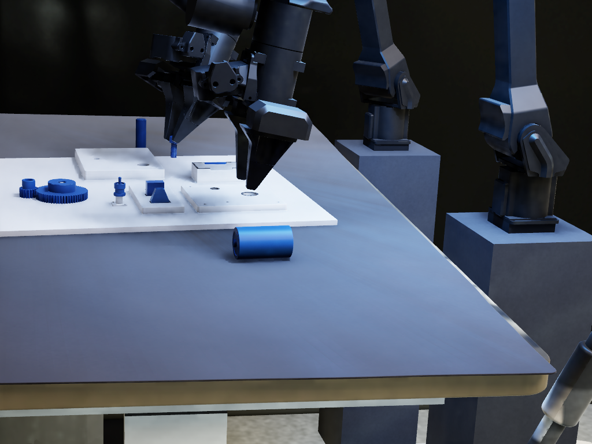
Prompt: Please determine whether the spot at pixel column 584, row 250 is closer to the camera than the blue cylindrical peg seen at column 139, row 129.
[A] Yes
[B] No
Response: A

Prompt: How far into the scene is the large blue cylinder seen at column 255, row 248, counting from the camera?
[A] 1.026 meters
[B] 0.474 meters
Response: A

Prompt: Give me the depth of the spot at pixel column 184, row 188.
[A] 1.267 meters
[B] 0.607 meters
Response: A

Prompt: distance from camera to the spot at pixel column 197, row 323?
[A] 1.397 meters
[B] 0.856 meters
Response: B

